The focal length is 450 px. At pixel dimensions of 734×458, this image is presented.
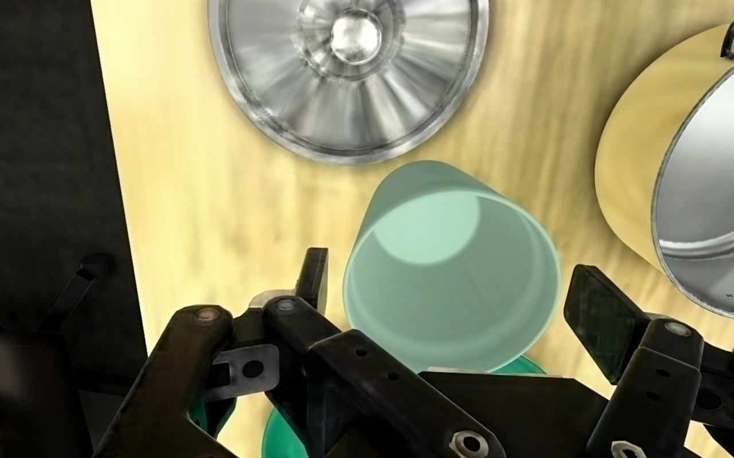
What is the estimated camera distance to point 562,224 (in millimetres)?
232

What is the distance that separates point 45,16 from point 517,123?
102.2 centimetres

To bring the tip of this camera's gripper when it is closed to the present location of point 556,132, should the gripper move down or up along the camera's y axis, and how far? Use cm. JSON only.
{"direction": "up", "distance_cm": 5.9}

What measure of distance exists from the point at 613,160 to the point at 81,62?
3.366 ft

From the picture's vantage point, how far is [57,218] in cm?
102.6

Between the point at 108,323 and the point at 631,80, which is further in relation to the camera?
the point at 108,323

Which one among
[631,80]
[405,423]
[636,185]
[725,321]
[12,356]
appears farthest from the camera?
[12,356]

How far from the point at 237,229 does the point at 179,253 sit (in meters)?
0.035

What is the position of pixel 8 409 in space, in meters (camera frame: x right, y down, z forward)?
(-0.697, 0.352, 0.874)

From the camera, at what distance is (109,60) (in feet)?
0.668

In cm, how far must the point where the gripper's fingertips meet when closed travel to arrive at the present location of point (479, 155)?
7.3

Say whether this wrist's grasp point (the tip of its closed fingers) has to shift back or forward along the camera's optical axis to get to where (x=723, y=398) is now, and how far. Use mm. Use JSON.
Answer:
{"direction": "back", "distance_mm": 62}

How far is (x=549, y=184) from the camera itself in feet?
0.734

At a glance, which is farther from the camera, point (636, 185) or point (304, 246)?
point (304, 246)

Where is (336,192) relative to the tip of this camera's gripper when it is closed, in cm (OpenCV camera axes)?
(-4.5, -3.2, 5.5)

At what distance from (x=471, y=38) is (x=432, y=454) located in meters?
0.175

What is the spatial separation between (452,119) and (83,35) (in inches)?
37.61

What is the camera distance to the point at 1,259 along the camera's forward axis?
1065mm

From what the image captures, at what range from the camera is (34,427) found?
0.891 metres

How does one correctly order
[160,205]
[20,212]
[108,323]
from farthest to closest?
[108,323] → [20,212] → [160,205]

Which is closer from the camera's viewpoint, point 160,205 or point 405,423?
point 405,423

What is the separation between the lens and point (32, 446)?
90.9cm

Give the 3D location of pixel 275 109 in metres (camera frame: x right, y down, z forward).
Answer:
(-0.042, -0.055, 0.206)

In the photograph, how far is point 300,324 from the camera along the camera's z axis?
0.342 ft

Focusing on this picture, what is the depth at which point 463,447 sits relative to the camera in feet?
0.225

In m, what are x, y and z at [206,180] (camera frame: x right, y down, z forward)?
(-0.080, -0.024, 0.224)

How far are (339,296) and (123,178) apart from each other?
0.411ft
